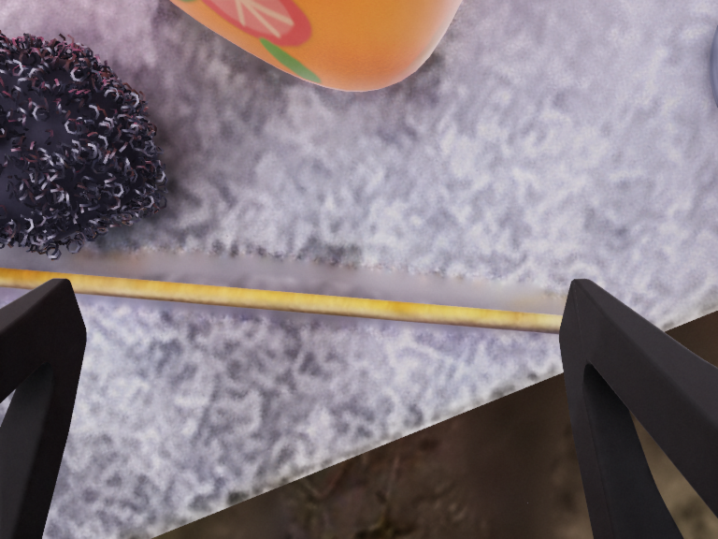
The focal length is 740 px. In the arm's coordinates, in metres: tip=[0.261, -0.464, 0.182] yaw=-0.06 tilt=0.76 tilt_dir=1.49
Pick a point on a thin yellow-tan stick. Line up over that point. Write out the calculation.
Thin yellow-tan stick: at (129, 290)
Where the gripper would land: (331, 311)
Error right in the picture ≈ -0.060 m
Error up in the picture ≈ 0.006 m
Picture right, in the arm's axes = (cos(yaw), sin(yaw)) = (cos(-0.06), sin(-0.06)) = (0.998, -0.060)
Picture up, in the arm's axes = (-sin(yaw), cos(yaw)) = (0.060, 0.998)
Move = error right · picture right + error up · picture up = -0.060 · (0.998, -0.060) + 0.006 · (0.060, 0.998) = (-0.060, 0.010) m
Target = tip + move = (0.261, -0.464) + (-0.060, 0.010) = (0.201, -0.454) m
Distance to move = √((-0.060)² + 0.010²) = 0.061 m
Lined up to begin with (within 0.02 m)? 0.061 ≥ 0.02, so no
